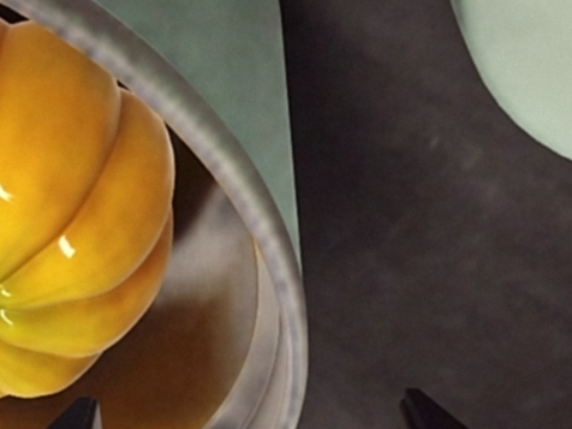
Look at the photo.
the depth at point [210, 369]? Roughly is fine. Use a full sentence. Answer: In this image, the depth of point [210, 369] is roughly 20 cm.
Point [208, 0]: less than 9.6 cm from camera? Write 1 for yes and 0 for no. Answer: 0
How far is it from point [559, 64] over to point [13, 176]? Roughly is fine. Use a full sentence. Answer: The estimated distance from point [13, 176] to point [559, 64] is 9 cm.
